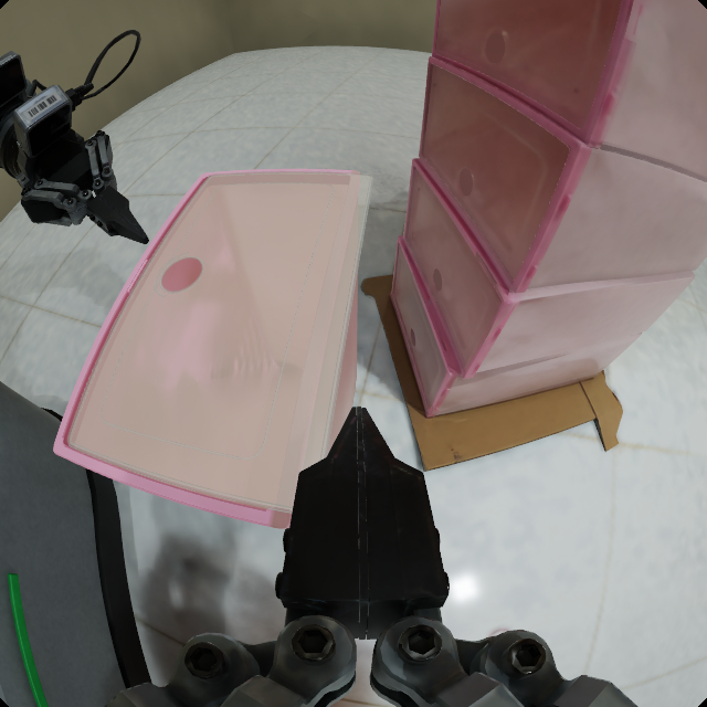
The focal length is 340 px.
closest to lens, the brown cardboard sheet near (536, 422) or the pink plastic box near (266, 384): The pink plastic box
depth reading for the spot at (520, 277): 201 millimeters
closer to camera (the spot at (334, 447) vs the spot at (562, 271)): The spot at (334, 447)
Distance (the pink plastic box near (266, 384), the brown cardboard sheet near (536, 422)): 406 millimeters
